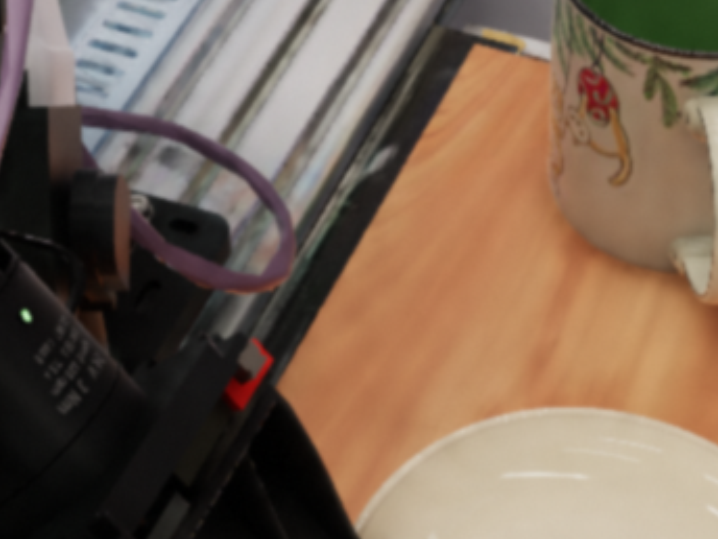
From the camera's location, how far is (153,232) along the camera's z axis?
73.0 cm

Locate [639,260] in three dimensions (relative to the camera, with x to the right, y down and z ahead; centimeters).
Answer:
(10.3, -0.3, 83.0)

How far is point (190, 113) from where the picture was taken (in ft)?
2.952

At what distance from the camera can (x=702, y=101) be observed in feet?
2.494

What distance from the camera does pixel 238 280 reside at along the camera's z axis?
2.472ft

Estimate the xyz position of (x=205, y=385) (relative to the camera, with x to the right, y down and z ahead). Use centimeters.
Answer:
(-3.7, 2.8, 55.2)

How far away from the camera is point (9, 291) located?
53.1 cm

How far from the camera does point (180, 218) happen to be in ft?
2.708

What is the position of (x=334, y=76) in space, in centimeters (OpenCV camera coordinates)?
(-1.0, -7.8, 91.2)

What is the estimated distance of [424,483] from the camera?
0.639 meters

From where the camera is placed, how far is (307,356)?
81.3 centimetres

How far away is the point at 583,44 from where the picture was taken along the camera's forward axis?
30.63 inches
